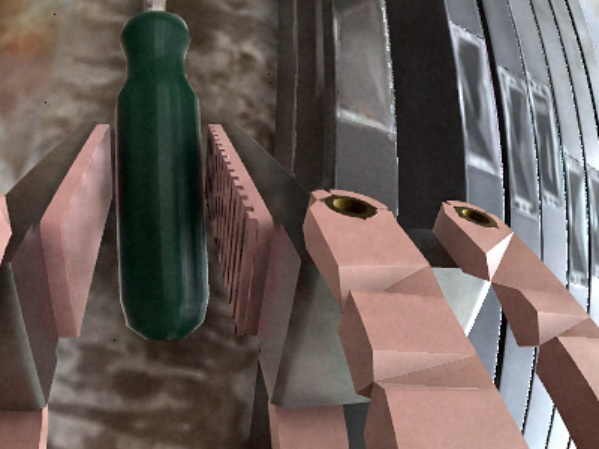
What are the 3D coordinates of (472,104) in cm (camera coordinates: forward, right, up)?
(13.1, 5.6, 3.9)

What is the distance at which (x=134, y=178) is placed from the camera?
0.297 feet

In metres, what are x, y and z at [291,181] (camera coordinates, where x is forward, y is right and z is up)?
(0.068, -0.001, 0.007)

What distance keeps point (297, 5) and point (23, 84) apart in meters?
0.089

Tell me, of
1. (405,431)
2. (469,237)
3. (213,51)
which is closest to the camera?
(405,431)

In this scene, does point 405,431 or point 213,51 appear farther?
point 213,51

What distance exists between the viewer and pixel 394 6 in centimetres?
16.3

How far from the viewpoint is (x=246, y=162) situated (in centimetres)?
7.6

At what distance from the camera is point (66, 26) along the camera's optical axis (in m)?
0.117

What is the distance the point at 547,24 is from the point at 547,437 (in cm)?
17.1

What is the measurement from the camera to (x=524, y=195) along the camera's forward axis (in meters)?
0.137

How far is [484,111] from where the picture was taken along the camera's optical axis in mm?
133

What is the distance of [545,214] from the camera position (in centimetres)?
14.1

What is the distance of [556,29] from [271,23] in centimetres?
13.6

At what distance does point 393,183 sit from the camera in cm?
10.7

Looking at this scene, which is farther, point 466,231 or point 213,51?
point 213,51

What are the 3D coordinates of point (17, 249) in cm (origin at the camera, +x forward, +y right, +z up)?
(3.8, -2.9, -0.2)

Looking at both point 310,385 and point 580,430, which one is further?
point 310,385

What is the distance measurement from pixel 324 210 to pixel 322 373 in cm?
2.1

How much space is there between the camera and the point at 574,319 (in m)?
0.036

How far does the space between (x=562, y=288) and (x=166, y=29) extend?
99 mm

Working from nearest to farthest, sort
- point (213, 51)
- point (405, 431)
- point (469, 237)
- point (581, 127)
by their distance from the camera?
point (405, 431) < point (469, 237) < point (213, 51) < point (581, 127)

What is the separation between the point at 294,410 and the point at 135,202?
0.058 m
